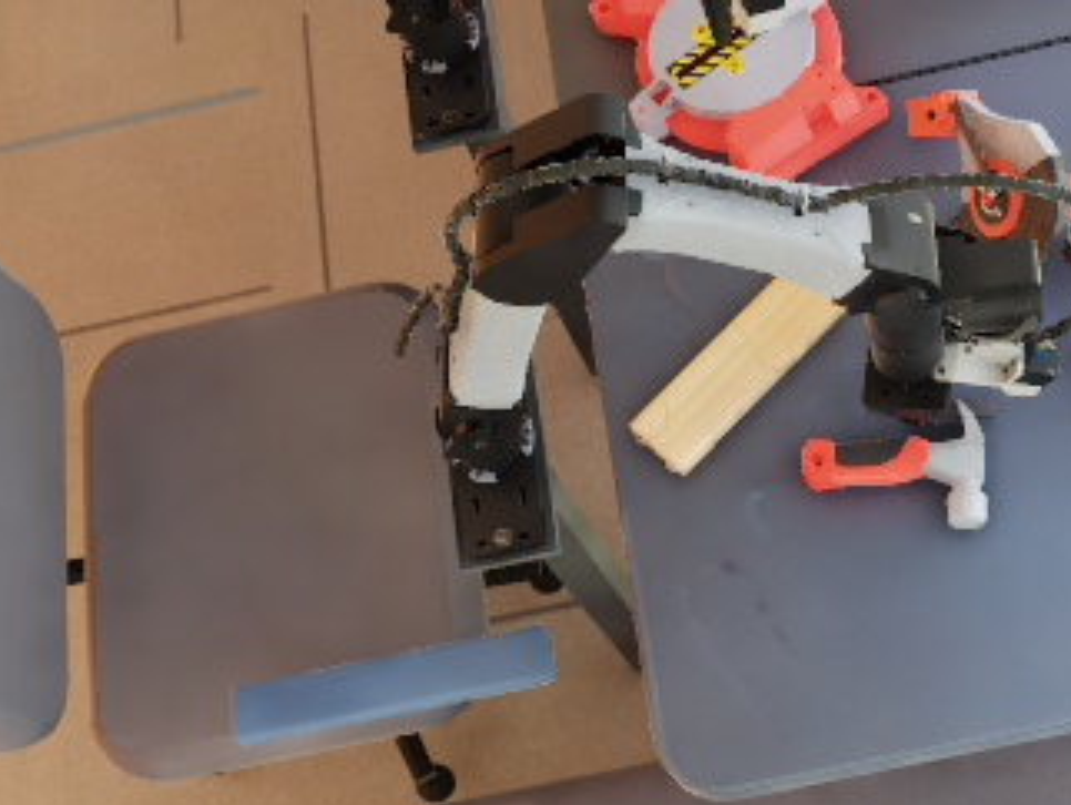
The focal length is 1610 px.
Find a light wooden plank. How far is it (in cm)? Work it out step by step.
Pixel: (693, 414)
Endpoints: (711, 342), (764, 395)
Size in the image = √((764 − 711)² + (395 − 342)²) = 75 px
Actual size ≈ 6.6 cm
Depth = focal length × actual size ÷ size in the image = 1610 × 6.6 ÷ 75 = 141.7 cm
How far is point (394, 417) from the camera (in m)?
1.71
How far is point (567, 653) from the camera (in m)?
2.06
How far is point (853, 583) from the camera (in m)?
1.30
